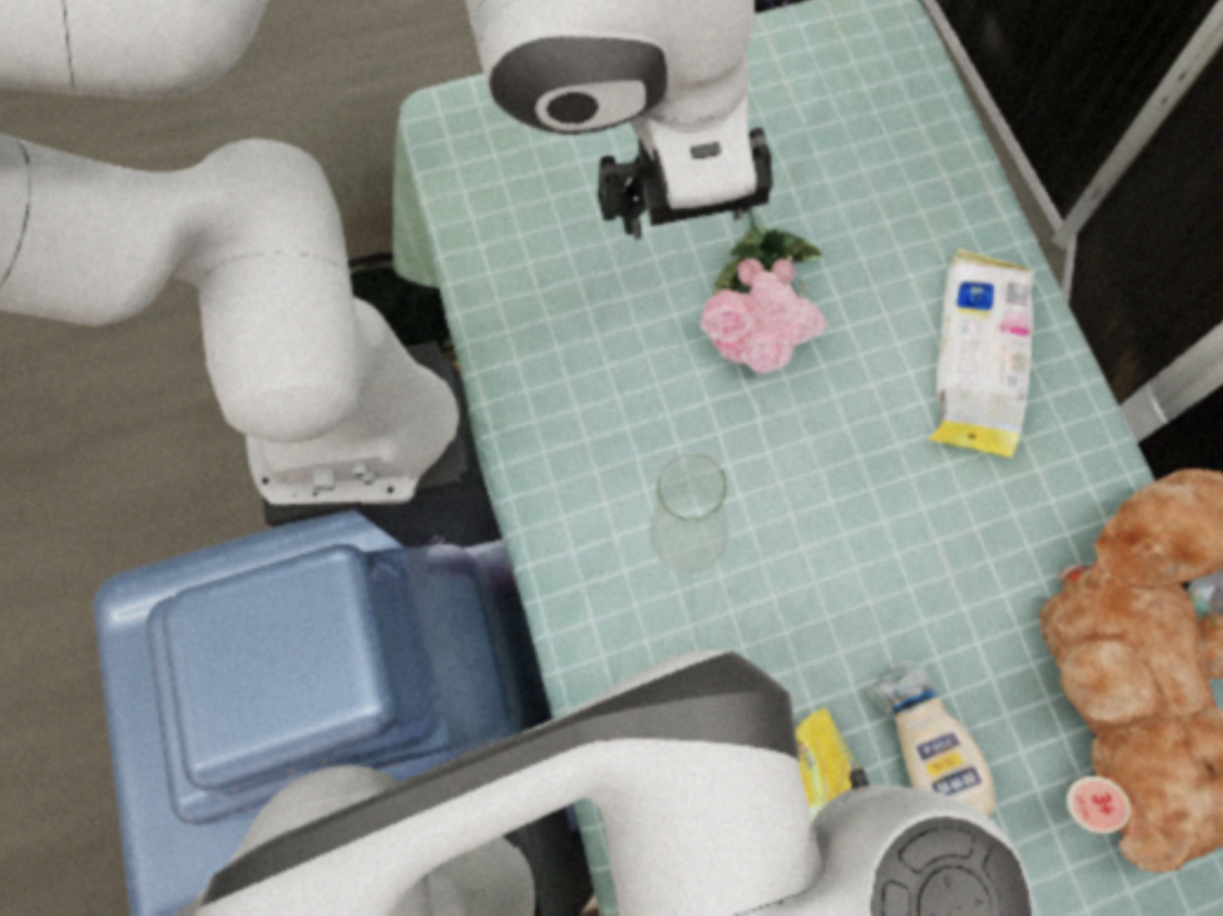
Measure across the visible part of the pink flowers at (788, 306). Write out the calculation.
Real size: about 14.0 cm
Edges: (719, 274), (827, 324)
Apparent size = sqrt((827 - 719)^2 + (324 - 274)^2) = 119 px
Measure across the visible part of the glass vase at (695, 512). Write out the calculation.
Real size: about 7.2 cm
Edges: (652, 512), (726, 512)
Apparent size = 726 - 652 = 74 px
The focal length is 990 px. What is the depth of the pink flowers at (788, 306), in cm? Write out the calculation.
Distance = focal length * real size / apparent size = 990 * 14.0 / 119 = 116.5 cm
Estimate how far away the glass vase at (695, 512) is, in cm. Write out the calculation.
Distance = focal length * real size / apparent size = 990 * 7.2 / 74 = 96.3 cm
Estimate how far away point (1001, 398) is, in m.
1.142
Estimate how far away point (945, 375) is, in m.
1.148
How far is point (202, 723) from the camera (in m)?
0.973
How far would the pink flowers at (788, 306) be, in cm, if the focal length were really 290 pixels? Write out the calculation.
Distance = focal length * real size / apparent size = 290 * 14.0 / 119 = 34.1 cm
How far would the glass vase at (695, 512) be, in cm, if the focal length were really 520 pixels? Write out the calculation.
Distance = focal length * real size / apparent size = 520 * 7.2 / 74 = 50.6 cm
